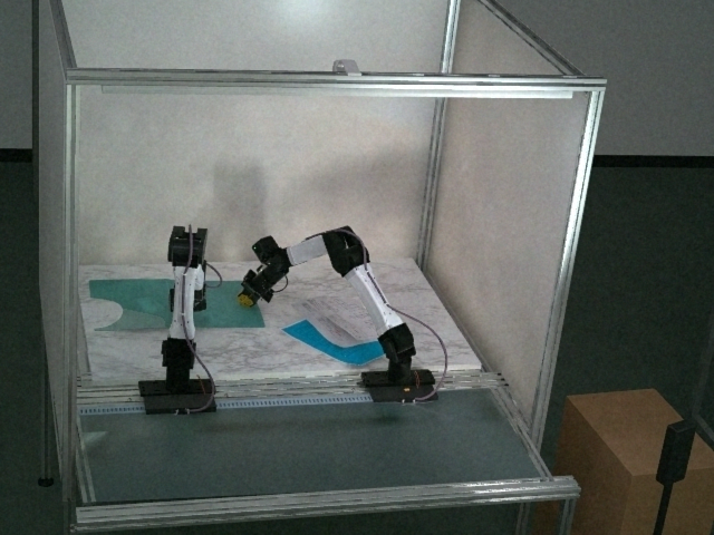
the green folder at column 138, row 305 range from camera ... 4.2 m
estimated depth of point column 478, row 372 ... 4.0 m
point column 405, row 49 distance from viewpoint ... 4.3 m
